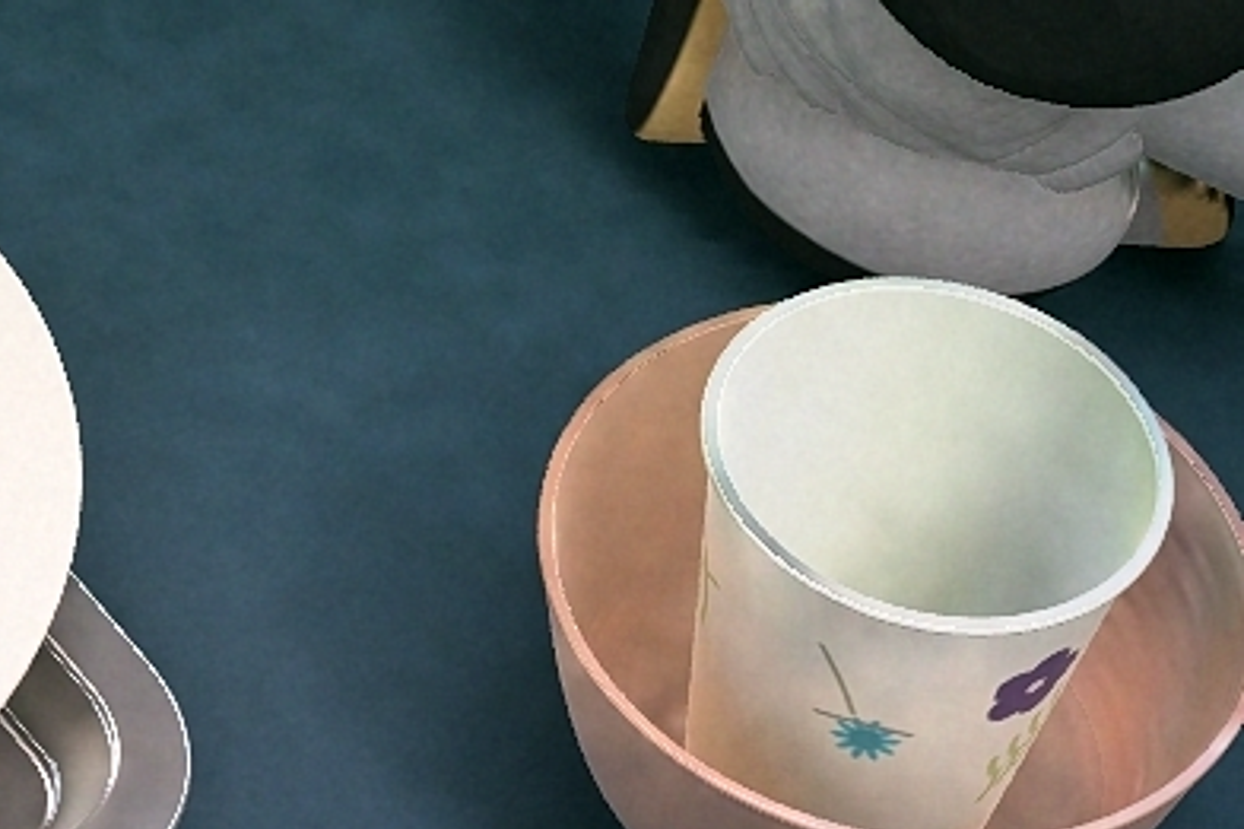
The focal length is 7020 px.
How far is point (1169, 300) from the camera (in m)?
1.266
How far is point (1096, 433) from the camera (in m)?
1.135
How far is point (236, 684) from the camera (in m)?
1.176
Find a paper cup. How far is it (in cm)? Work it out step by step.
Location: (896, 570)
Edges: (701, 453), (1088, 647)
Size in pixels = √((1088 - 701)² + (647 - 453)²) = 433 px
True size ≈ 6.9 cm
Depth = focal length · true size / size in pixels = 7020 · 6.9 / 433 = 111.9 cm
